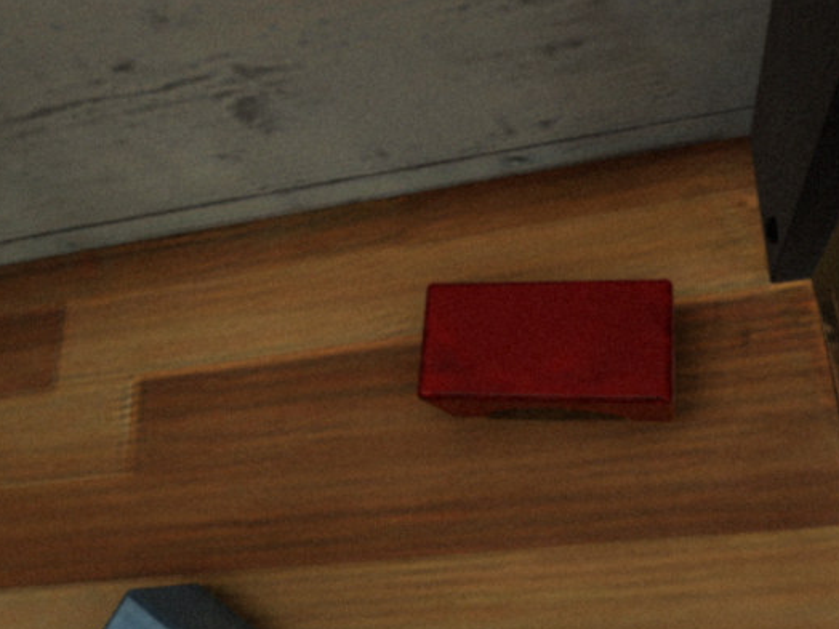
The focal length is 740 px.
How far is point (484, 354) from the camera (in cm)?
17.6
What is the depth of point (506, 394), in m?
0.172
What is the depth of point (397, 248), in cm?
22.4
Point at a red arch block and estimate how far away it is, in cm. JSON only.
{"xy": [517, 351], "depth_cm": 17.4}
